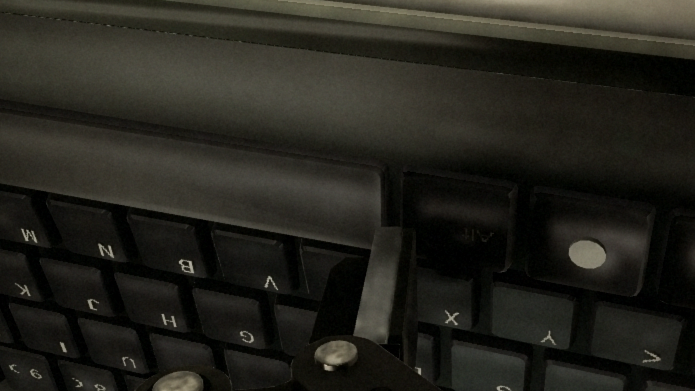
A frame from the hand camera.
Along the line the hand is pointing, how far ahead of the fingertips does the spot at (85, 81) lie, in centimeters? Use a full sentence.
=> The approach depth from the fingertips to the spot at (85, 81) is about 0.6 cm.
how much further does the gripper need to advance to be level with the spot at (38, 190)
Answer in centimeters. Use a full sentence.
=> Depth-wise, along the approach, the spot at (38, 190) lies in front of the fingers by 1.7 cm.
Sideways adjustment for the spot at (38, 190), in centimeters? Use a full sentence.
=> To be in line with the spot at (38, 190), the fingertips should slide 12.4 cm left.
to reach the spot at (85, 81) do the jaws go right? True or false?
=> false
